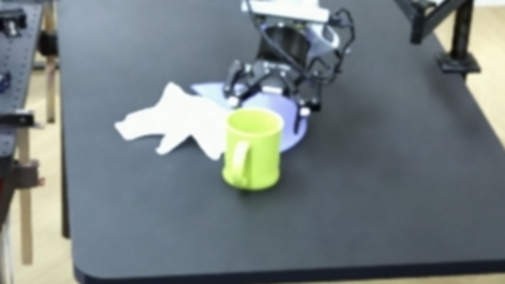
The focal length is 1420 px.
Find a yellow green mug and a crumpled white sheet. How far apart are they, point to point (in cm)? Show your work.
Yellow green mug: pixel (241, 139), depth ≈ 208.1 cm
Crumpled white sheet: pixel (205, 125), depth ≈ 223.9 cm
Difference across the image ≈ 6.8 cm
Depth difference = 223.9 - 208.1 = 15.8 cm
Total distance = √(difference across the image² + depth difference²) = √(6.8² + 15.8²) = 17.2 cm
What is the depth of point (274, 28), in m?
2.207
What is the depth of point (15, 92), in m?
2.309
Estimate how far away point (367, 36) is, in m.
2.637
